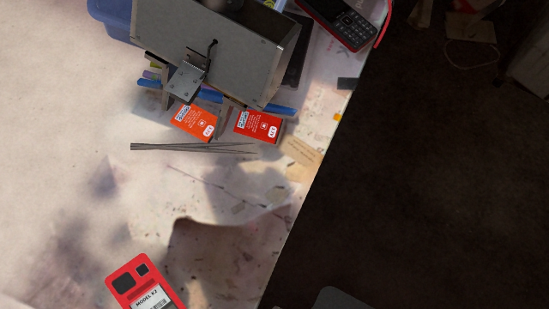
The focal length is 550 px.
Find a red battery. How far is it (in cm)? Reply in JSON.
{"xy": [258, 123], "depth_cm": 64.7}
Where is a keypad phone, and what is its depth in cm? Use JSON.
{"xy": [320, 10], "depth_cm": 72.8}
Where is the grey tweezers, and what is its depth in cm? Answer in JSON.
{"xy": [176, 146], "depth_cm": 61.8}
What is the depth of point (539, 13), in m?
1.52
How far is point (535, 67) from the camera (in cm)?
161.4
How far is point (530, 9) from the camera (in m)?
1.64
